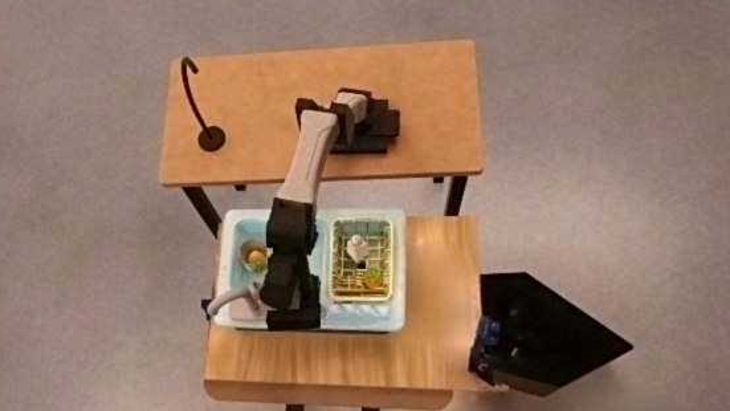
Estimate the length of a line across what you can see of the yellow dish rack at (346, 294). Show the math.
True span ≈ 13.2 cm
Edge pixels: (329, 259), (393, 259)
Apparent span = 393 - 329 = 64 px
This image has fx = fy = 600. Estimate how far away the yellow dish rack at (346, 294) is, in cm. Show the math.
Depth = focal length × true span / apparent span = 600 × 13.2 / 64 = 123.8 cm
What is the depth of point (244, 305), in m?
1.258
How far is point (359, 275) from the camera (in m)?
1.317
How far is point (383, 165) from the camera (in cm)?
146.0
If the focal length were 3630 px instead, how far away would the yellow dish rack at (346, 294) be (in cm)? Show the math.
Depth = focal length × true span / apparent span = 3630 × 13.2 / 64 = 748.7 cm
